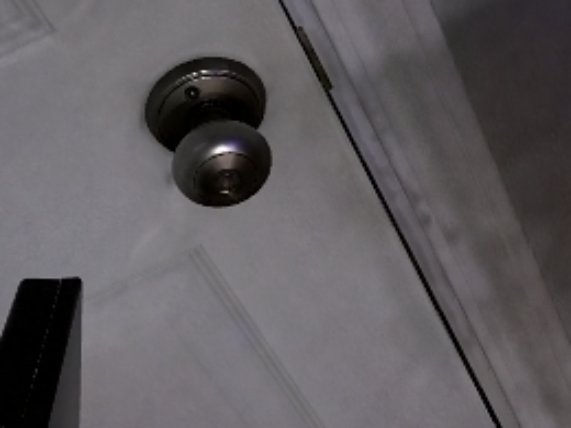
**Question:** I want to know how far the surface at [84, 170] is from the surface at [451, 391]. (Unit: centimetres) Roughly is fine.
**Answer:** 35 cm

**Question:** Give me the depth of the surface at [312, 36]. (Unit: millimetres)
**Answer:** 665 mm

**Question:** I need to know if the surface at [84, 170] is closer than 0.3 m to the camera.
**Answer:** no

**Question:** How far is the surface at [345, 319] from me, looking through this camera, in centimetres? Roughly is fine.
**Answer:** 83 cm

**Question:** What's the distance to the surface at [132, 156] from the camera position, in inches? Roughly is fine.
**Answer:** 27 in

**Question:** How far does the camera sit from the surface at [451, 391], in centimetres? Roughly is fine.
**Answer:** 91 cm

